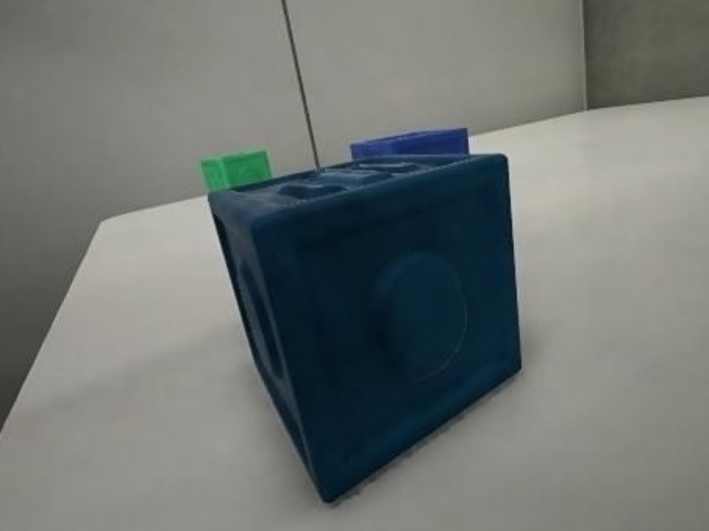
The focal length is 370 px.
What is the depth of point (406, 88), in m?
0.724
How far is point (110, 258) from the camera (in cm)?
26.9
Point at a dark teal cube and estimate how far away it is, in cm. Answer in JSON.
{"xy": [386, 313], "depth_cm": 6.6}
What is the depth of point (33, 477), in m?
0.084
